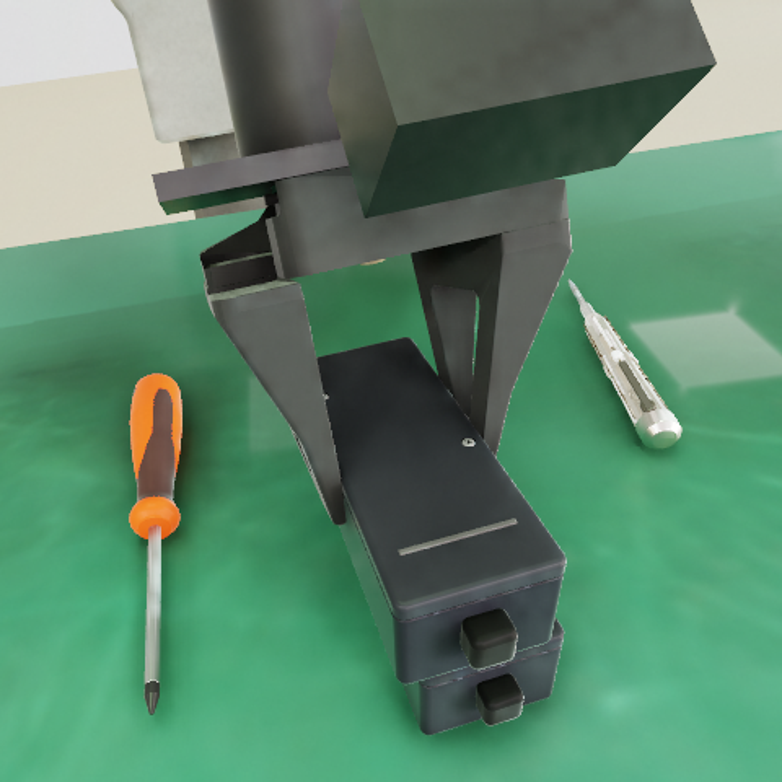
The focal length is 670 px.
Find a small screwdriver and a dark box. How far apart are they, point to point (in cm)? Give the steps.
Small screwdriver: at (628, 386), depth ≈ 29.4 cm
Dark box: at (494, 686), depth ≈ 18.4 cm
Difference across the image ≈ 12.2 cm
Depth difference = 29.4 − 18.4 = 11.0 cm
Straight-line distance = √(difference across the image² + depth difference²) = √(12.2² + 11.0²) = 16.4 cm
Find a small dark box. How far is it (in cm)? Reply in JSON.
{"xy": [523, 624], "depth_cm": 16.5}
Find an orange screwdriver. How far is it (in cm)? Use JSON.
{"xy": [158, 458], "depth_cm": 28.2}
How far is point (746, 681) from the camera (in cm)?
20.1
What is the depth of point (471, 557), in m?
0.157
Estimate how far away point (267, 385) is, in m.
0.160
